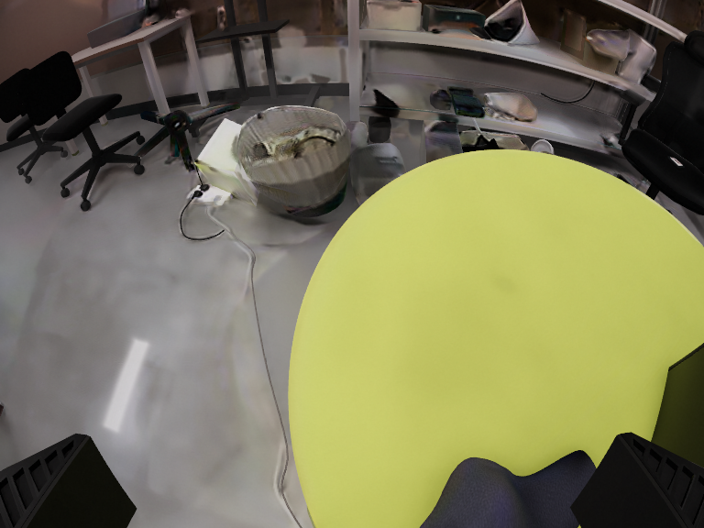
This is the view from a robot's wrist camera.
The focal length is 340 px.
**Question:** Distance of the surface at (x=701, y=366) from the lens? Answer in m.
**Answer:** 0.165 m.

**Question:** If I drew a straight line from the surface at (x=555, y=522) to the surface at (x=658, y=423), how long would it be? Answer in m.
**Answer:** 0.150 m.

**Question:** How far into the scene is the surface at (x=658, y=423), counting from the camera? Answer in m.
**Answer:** 0.185 m.

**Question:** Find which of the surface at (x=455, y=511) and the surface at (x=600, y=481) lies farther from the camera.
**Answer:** The surface at (x=455, y=511).

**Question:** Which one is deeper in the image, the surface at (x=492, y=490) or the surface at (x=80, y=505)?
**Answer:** The surface at (x=492, y=490).

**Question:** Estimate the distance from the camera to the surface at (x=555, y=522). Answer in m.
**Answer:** 0.141 m.

